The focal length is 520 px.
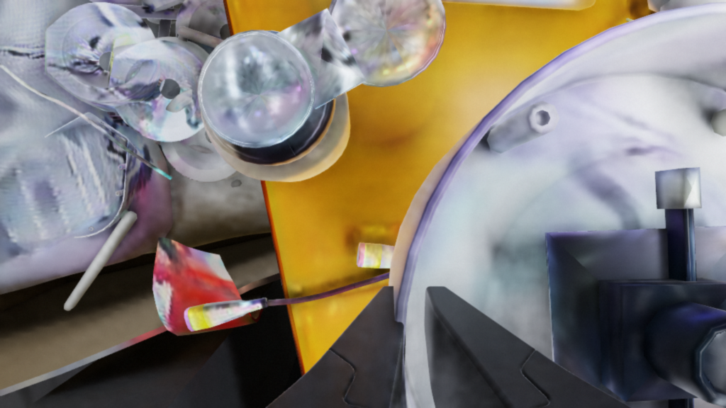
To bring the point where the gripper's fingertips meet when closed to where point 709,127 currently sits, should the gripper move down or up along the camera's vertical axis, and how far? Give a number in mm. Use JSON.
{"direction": "up", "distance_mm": 42}

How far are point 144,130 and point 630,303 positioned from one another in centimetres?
63.4

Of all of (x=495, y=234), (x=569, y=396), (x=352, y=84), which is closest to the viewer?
(x=569, y=396)

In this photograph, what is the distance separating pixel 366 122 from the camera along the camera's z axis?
1.050 ft

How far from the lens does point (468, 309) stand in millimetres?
96

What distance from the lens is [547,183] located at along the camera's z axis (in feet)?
0.415

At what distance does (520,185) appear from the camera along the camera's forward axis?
126 millimetres

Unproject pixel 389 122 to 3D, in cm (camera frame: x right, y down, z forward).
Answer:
(1.6, -5.0, 32.0)

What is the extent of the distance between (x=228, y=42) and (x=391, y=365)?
6.25 inches

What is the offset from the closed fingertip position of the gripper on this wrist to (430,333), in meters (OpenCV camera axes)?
(0.003, 0.002, -0.012)

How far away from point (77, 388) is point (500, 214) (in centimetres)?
45.3

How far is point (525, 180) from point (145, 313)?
520mm

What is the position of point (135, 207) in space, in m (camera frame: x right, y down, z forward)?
(-0.272, 0.005, 0.627)

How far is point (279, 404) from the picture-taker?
0.064 metres

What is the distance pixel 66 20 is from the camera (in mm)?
603

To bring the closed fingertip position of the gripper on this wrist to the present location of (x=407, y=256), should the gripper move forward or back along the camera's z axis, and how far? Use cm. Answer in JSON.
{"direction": "back", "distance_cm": 2.4}

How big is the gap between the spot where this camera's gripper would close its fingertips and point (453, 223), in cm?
2.5

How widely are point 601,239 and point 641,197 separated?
1.8cm

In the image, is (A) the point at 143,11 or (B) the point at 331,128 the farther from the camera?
(A) the point at 143,11

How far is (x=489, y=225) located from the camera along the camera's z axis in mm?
126

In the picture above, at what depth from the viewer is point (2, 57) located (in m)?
0.576

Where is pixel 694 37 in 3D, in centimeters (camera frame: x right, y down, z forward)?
(6.5, -3.3, 10.3)

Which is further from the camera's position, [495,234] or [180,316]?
[180,316]

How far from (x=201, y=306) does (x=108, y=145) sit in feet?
1.244

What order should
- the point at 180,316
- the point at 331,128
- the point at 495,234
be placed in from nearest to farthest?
the point at 495,234, the point at 331,128, the point at 180,316

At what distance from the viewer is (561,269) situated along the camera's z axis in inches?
4.31
